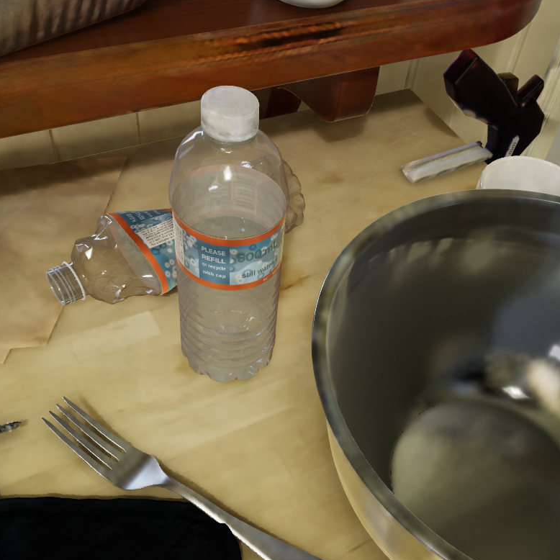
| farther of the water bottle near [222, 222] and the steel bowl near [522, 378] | The steel bowl. |
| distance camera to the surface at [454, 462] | 429 mm. |
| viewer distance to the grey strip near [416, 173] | 629 mm. |
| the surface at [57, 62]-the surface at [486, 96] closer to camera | The surface at [57, 62]. |
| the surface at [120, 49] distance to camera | 438 mm. |
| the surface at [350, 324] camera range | 398 mm. |
